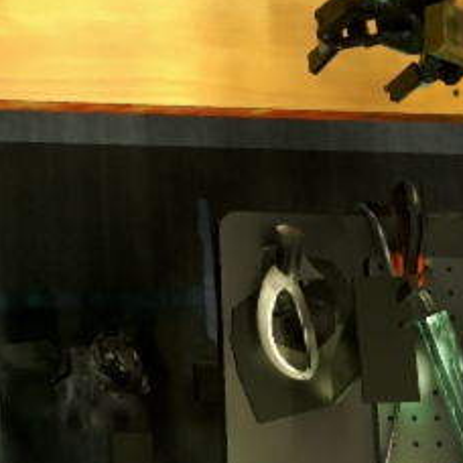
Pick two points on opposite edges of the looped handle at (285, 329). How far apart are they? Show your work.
True span ~ 12.1 cm
Edges: (276, 253), (292, 377)
Span in the image = sqrt((292 - 276)**2 + (377 - 253)**2) = 125 px
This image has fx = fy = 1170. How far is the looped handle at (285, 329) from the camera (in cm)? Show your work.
Distance = focal length * true span / span in the image = 1170 * 12.1 / 125 = 113.3 cm
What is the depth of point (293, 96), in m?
1.195
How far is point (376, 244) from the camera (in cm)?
119.9
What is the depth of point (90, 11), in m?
1.158
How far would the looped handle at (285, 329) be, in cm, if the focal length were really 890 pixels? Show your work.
Distance = focal length * true span / span in the image = 890 * 12.1 / 125 = 86.2 cm
